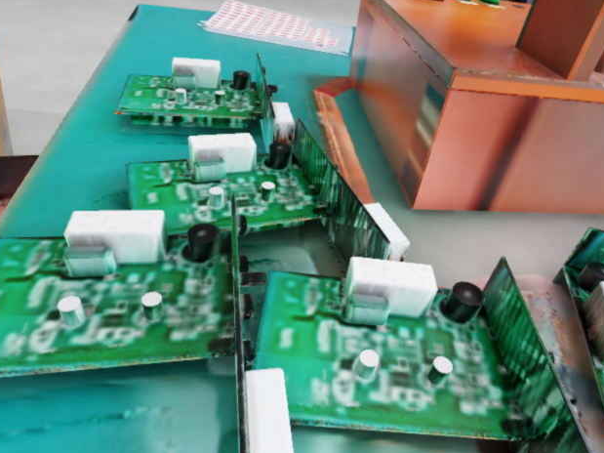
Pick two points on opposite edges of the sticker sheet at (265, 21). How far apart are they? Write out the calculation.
Real size: about 15.2 cm
Edges: (215, 12), (352, 37)
Size in the image = sqrt((352 - 215)^2 + (37 - 12)^2) = 139 px
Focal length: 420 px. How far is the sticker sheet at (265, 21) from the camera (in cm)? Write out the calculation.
Depth = focal length * real size / size in the image = 420 * 15.2 / 139 = 45.9 cm
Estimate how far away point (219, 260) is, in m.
0.16
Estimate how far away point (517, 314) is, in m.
0.14
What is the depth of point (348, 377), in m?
0.13
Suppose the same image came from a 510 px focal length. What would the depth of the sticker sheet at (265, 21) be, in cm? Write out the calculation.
Depth = focal length * real size / size in the image = 510 * 15.2 / 139 = 55.8 cm
